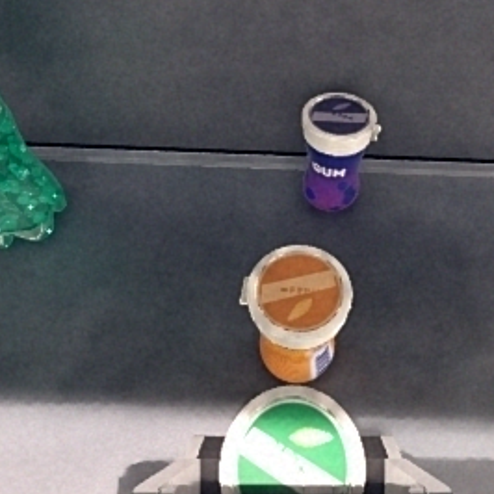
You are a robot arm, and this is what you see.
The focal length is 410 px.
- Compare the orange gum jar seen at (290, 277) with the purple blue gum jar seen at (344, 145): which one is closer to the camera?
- That's the orange gum jar.
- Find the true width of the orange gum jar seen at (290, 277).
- I'd estimate 48 mm.
